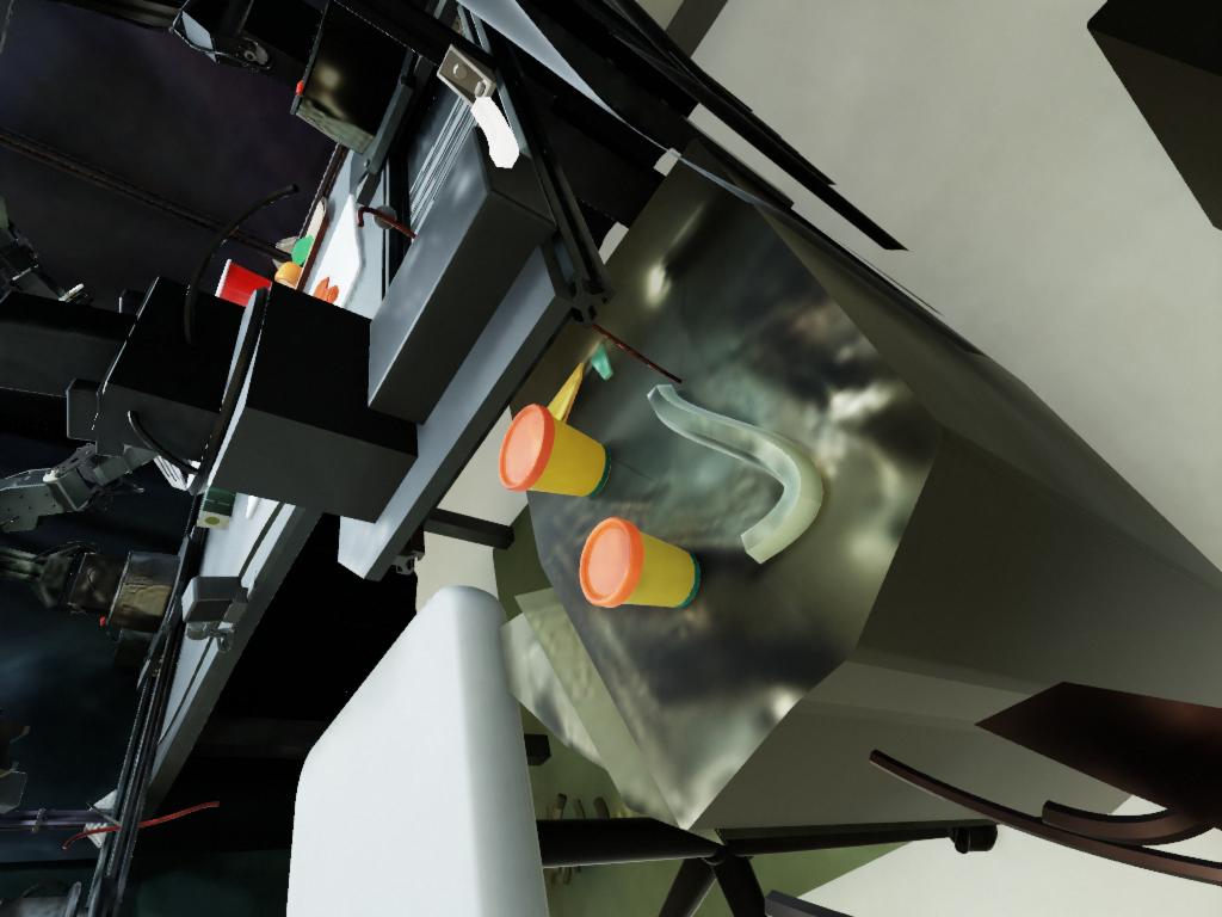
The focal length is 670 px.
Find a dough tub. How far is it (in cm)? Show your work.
Position in the image: (662, 576)
Endpoints: (579, 562), (698, 562)
Apparent size = 698 − 579 = 119 px
Physical size ≈ 7.2 cm
Depth = focal length × physical size / apparent size = 670 × 7.2 / 119 = 40.5 cm
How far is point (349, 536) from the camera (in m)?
0.365
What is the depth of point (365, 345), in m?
0.344
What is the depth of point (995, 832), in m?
0.752
